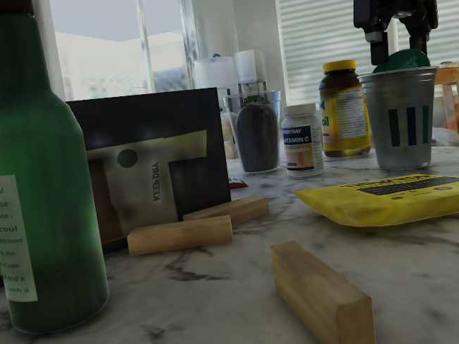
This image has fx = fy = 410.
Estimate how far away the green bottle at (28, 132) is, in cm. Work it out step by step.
Real size ≈ 15.3 cm
Opposite edges: (8, 10), (61, 329)
Size in the image = √((61 − 8)² + (329 − 10)²) = 323 px
Depth = focal length × real size ÷ size in the image = 410 × 15.3 ÷ 323 = 19.4 cm
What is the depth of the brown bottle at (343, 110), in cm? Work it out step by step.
Real size ≈ 14.3 cm
Opposite edges: (339, 69), (348, 157)
Size in the image = √((348 − 339)² + (157 − 69)²) = 88 px
Depth = focal length × real size ÷ size in the image = 410 × 14.3 ÷ 88 = 66.6 cm
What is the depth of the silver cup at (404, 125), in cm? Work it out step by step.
Real size ≈ 12.1 cm
Opposite edges: (397, 69), (410, 169)
Size in the image = √((410 − 397)² + (169 − 69)²) = 101 px
Depth = focal length × real size ÷ size in the image = 410 × 12.1 ÷ 101 = 49.1 cm
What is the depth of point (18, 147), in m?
0.187
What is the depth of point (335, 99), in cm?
65.7
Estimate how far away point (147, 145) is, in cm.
33.3
